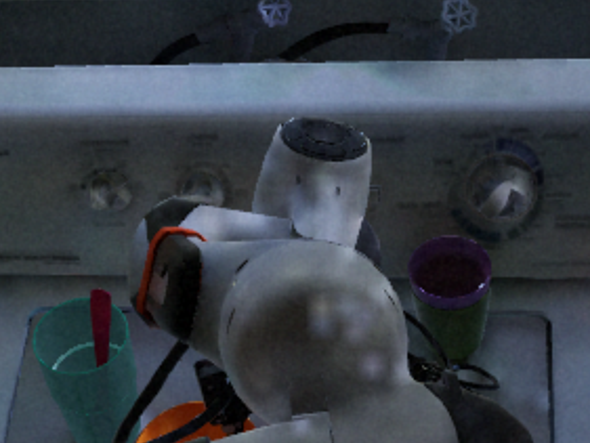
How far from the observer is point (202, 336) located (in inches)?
42.06

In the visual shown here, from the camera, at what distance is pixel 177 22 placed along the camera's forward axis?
185.2 cm

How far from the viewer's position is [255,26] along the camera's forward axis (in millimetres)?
1820

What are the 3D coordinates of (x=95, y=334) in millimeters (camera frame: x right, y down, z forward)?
(-181, 103, 1558)

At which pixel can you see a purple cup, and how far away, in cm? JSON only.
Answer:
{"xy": [431, 278], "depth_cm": 163.4}

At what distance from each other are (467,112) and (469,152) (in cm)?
3.8

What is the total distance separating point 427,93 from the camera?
1623 mm

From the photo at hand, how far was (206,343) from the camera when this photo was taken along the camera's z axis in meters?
1.065

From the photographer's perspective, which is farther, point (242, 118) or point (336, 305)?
point (242, 118)

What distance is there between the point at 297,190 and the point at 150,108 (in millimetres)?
410

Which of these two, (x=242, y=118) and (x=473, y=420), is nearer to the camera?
(x=473, y=420)

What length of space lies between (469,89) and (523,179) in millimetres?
98

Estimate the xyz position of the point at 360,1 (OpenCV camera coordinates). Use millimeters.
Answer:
(69, -232, 1805)

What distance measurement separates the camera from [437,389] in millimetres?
910

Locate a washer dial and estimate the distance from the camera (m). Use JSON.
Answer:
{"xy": [494, 192], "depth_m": 1.611}

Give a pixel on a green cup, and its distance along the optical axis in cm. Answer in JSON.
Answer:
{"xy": [471, 326], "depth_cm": 159.6}

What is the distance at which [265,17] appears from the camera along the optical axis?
1.778 m

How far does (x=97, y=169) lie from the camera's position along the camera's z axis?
1.669 metres

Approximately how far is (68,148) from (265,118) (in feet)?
0.650
